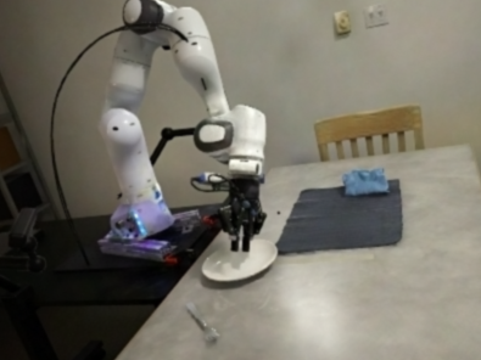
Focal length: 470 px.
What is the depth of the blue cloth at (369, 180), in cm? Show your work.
Actual span ≈ 12.8 cm
Endpoints: (343, 184), (385, 179)
Span in the image = √((385 - 343)² + (184 - 179)²) = 42 px
Distance from the camera = focal length · actual span / span in the image = 470 · 12.8 / 42 = 143.2 cm
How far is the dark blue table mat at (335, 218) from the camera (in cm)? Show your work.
Actual span ≈ 32.9 cm
Endpoints: (286, 224), (401, 211)
Span in the image = √((401 - 286)² + (224 - 211)²) = 116 px
Distance from the camera = focal length · actual span / span in the image = 470 · 32.9 / 116 = 133.3 cm
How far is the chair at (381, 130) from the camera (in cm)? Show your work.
Actual span ≈ 41.8 cm
Endpoints: (316, 140), (422, 125)
Span in the image = √((422 - 316)² + (140 - 125)²) = 107 px
Distance from the camera = focal length · actual span / span in the image = 470 · 41.8 / 107 = 183.6 cm
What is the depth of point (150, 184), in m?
1.42
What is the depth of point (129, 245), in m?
1.43
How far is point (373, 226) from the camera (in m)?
1.23
